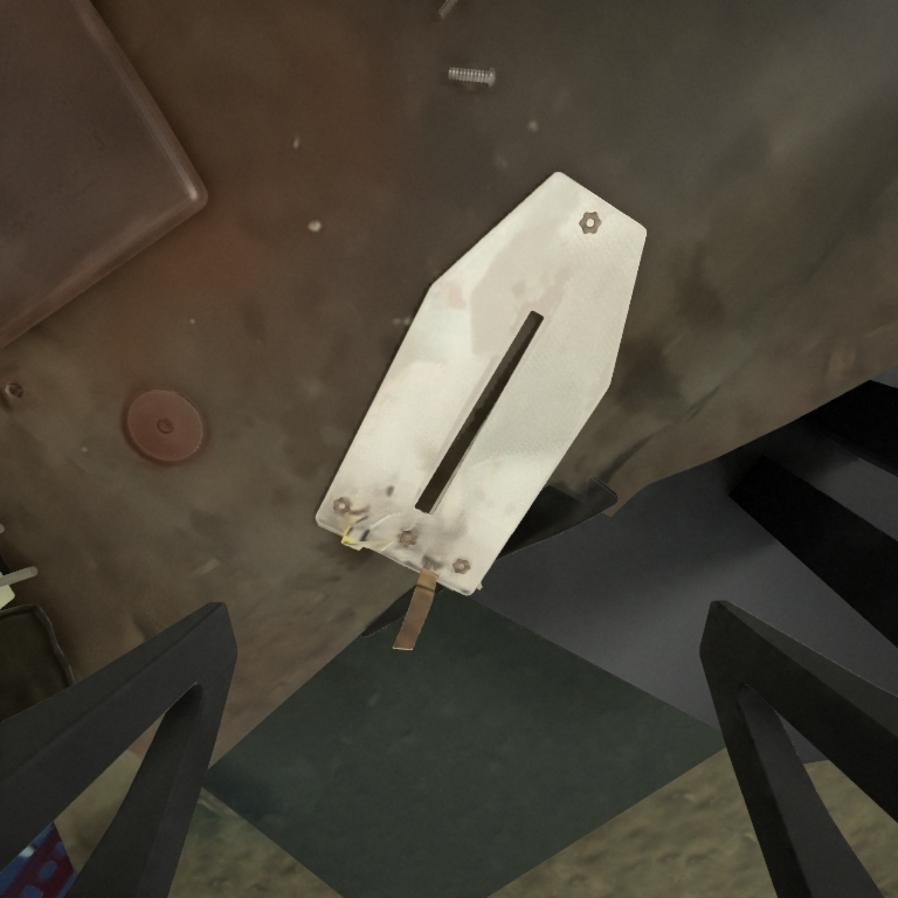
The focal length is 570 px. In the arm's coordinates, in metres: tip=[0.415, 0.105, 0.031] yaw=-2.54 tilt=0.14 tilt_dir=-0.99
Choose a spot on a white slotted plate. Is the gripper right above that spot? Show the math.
White slotted plate: pixel (587, 258)
Going straight down, the gripper lands at: (461, 429)
Offset right in the picture ≈ 0.046 m
Offset up in the picture ≈ 0.067 m
Picture right, in the arm's axes = (cos(yaw), sin(yaw)) = (cos(-2.54), sin(-2.54)) = (-0.824, -0.566)
Picture up, in the arm's axes = (-sin(yaw), cos(yaw)) = (0.566, -0.824)
Move = offset right * picture right + offset up * picture up = 0.046 * (-0.824, -0.566) + 0.067 * (0.566, -0.824) = (0.000, -0.081) m
Target = tip + move = (0.415, 0.105) + (0.000, -0.081) = (0.415, 0.024) m
Distance to move = sqrt(0.000^2 + (-0.081)^2) = 0.081 m
Lined up (within 0.02 m)? 0.081 >= 0.02, so no
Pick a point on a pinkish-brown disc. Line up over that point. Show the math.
Pinkish-brown disc: pixel (179, 434)
Going straight down, the gripper lands at: (461, 429)
Offset right in the picture ≈ -0.115 m
Offset up in the picture ≈ 0.002 m
Picture right, in the arm's axes = (cos(yaw), sin(yaw)) = (cos(-2.54), sin(-2.54)) = (-0.824, -0.566)
Picture up, in the arm's axes = (-sin(yaw), cos(yaw)) = (0.566, -0.824)
Move = offset right * picture right + offset up * picture up = -0.115 * (-0.824, -0.566) + 0.002 * (0.566, -0.824) = (0.096, 0.063) m
Target = tip + move = (0.415, 0.105) + (0.096, 0.063) = (0.511, 0.168) m
Distance to move = sqrt(0.096^2 + 0.063^2) = 0.115 m
Already lined up (within 0.02 m)? 0.115 >= 0.02, so no
